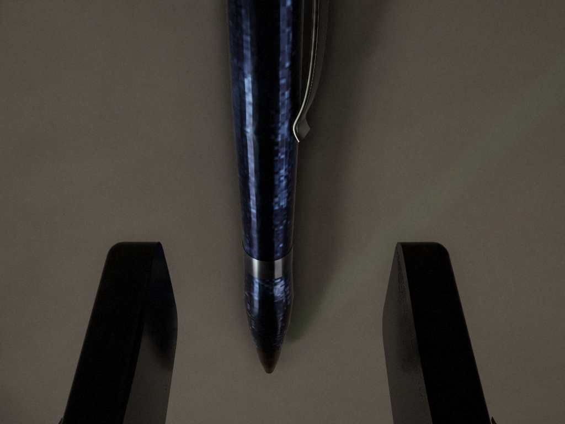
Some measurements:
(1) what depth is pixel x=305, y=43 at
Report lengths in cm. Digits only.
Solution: 11.0
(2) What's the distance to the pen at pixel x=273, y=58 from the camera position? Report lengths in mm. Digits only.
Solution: 99
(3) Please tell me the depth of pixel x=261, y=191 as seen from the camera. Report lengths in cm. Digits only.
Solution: 11.9
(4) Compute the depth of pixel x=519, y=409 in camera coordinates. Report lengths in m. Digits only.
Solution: 0.201
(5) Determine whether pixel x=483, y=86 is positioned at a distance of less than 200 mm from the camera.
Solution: yes
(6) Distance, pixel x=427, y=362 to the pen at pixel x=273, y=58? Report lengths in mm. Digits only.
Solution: 50
